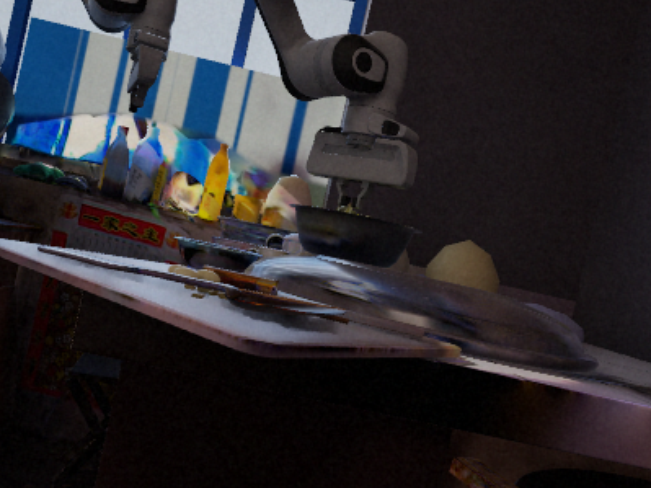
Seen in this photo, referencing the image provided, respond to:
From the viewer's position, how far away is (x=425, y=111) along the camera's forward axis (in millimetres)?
1878

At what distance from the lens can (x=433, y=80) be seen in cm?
188.1

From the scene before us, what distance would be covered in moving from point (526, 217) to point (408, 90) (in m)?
0.547

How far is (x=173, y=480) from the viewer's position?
1.925 ft

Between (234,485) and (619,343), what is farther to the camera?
(619,343)

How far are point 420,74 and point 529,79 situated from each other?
350 mm

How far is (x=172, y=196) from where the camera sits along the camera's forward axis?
5.900 ft

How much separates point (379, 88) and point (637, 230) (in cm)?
109.3

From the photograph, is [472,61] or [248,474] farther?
[472,61]

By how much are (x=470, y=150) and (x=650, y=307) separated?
0.677 meters

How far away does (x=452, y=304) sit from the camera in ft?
2.528

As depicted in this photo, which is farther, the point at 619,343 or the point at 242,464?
the point at 619,343

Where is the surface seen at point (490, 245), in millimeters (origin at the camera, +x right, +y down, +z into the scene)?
(519, 6, 1903)

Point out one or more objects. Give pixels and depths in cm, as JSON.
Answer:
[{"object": "yellow bottle", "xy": [216, 175], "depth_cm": 180.1}]

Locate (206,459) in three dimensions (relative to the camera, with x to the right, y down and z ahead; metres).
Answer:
(-0.121, 0.218, 0.590)

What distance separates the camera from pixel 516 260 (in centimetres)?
191.3

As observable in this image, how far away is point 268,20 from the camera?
3.221ft

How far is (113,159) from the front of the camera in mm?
1783
